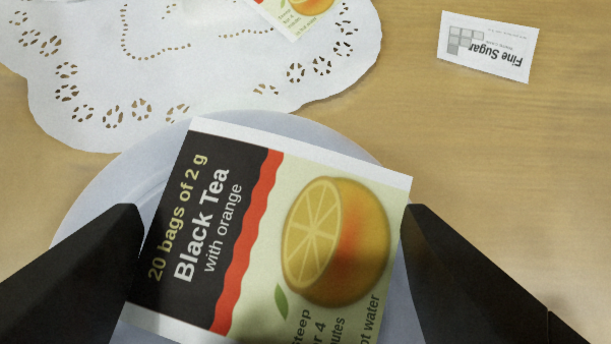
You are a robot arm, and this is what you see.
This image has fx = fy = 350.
**how much further is the small white paper packet seen at [479, 35] than the surface at [301, 251] from the cam
(Unit: centimetres)**
Looks like 12.4 centimetres.

**How much distance separates the camera from the surface at [53, 88] in centimetres?**
Estimated at 19.5 centimetres.

**Could you estimate how far the white paper doily seen at [256, 56] is from the camera in centimetres?**
It's about 20.6 centimetres away.

**Work out how far the surface at [567, 216] is from the camera's viewpoint. (Unit: centimetres)**
18.7 centimetres, roughly.

**What distance is the surface at [546, 68] from the camera at in centimetres?**
The surface at [546, 68] sits about 21.2 centimetres away.

**How far does the surface at [398, 48] lie from the point of view of this shot in centimetres?**
It's about 21.3 centimetres away.

